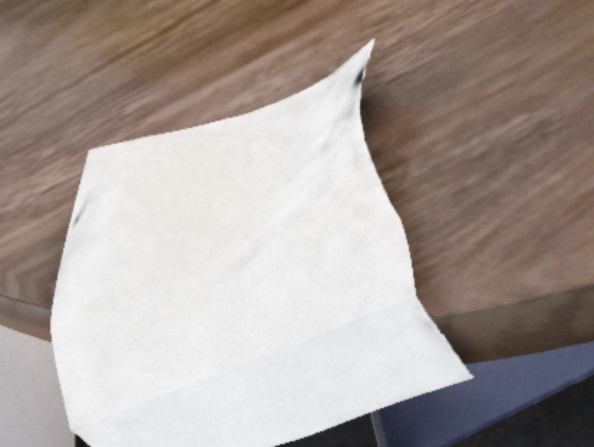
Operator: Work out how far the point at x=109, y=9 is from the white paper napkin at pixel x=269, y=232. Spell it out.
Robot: One hundred thirty-three millimetres.
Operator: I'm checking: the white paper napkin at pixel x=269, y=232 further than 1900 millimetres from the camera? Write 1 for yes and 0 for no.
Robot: 0
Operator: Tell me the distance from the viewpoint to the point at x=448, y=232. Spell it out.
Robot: One thousand eighty-eight millimetres.
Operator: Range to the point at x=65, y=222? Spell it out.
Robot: One thousand one hundred sixty-nine millimetres.
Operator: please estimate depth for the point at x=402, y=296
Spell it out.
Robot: One thousand seventy-two millimetres.
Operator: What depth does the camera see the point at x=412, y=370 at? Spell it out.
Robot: One thousand eighty-six millimetres.
